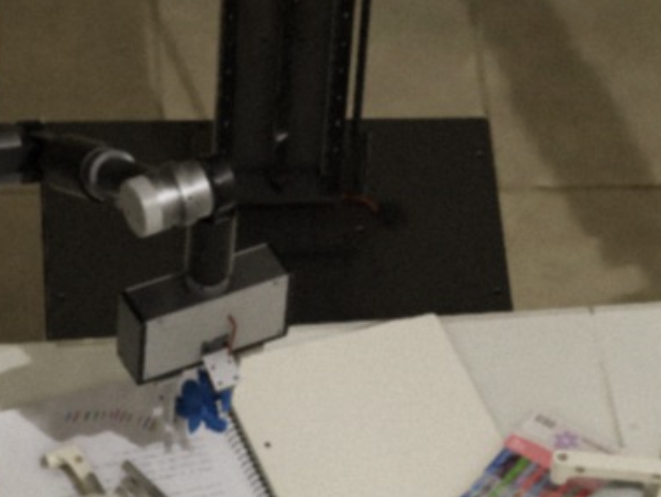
Estimate depth: the surface at (81, 304). (in feet)

roughly 16.3 feet

What's the distance from my viewpoint to the surface at (375, 175)? (in feet)

roughly 16.8 feet

I'd like the distance from the camera to the surface at (7, 321). (in feet)

roughly 17.9 feet

In this photo, does the surface at (558, 293) lie less than 40 feet from the point the shot was taken from? Answer yes or no.

yes

Range to the surface at (466, 475)? (in feet)

roughly 14.1 feet

What's the depth of the surface at (204, 306) in this frame? (in feet)

roughly 13.4 feet

